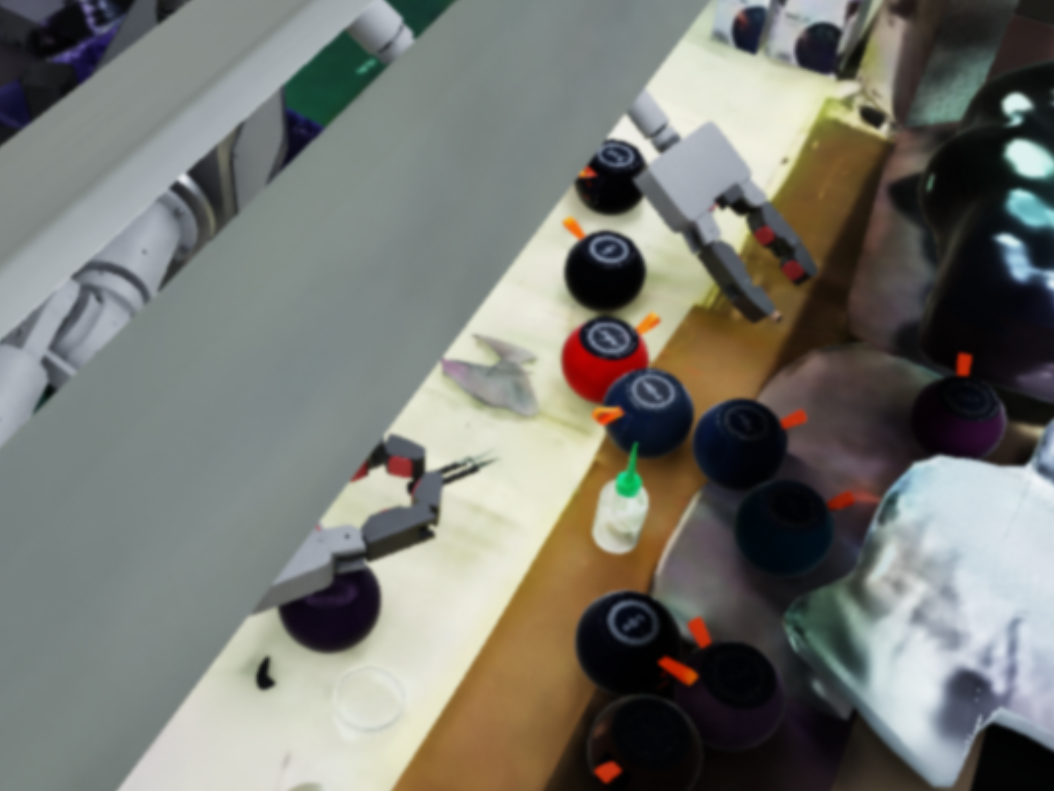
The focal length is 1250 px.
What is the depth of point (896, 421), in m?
1.89
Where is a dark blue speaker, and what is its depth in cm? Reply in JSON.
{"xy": [725, 437], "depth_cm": 172.2}
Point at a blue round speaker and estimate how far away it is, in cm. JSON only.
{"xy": [623, 414], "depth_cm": 175.9}
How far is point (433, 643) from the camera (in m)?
1.61
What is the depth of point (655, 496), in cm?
177.3
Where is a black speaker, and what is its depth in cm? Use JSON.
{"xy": [631, 758], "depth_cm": 140.1}
